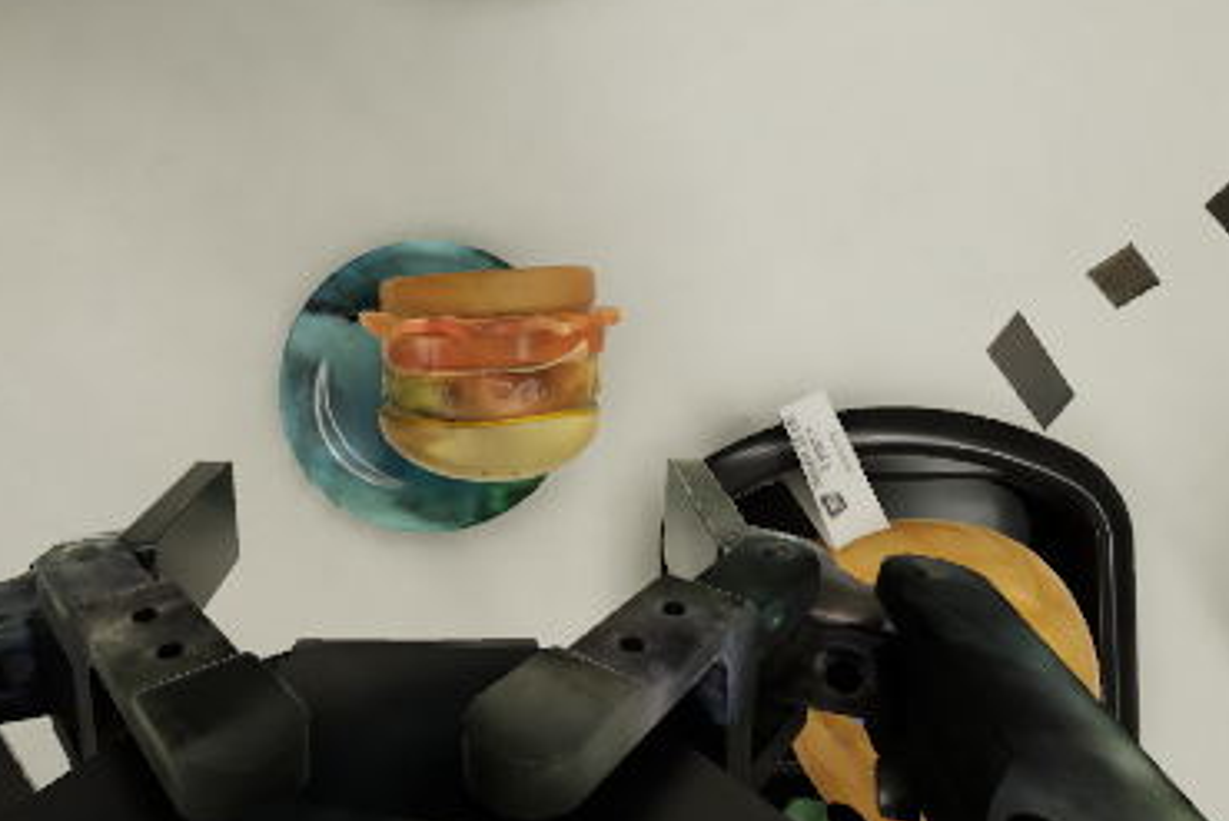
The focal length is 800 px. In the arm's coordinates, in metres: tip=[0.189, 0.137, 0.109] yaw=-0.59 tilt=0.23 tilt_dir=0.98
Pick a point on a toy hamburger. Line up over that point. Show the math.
Toy hamburger: at (486, 347)
Where the gripper would land: (467, 455)
Gap right in the image ~ 0.005 m
Gap up in the image ~ 0.030 m
Image right, in the arm's axes = (cos(yaw), sin(yaw)) = (cos(-0.59), sin(-0.59)) = (0.831, -0.556)
Image up, in the arm's axes = (-sin(yaw), cos(yaw)) = (0.556, 0.831)
Move = gap right * image right + gap up * image up = 0.005 * (0.831, -0.556) + 0.030 * (0.556, 0.831) = (0.021, 0.022) m
Goal = tip + move = (0.189, 0.137) + (0.021, 0.022) = (0.210, 0.159) m
Length of the move = sqrt(0.021**2 + 0.022**2) = 0.030 m
Already lined up (within 0.02 m)? 0.030 >= 0.02, so no
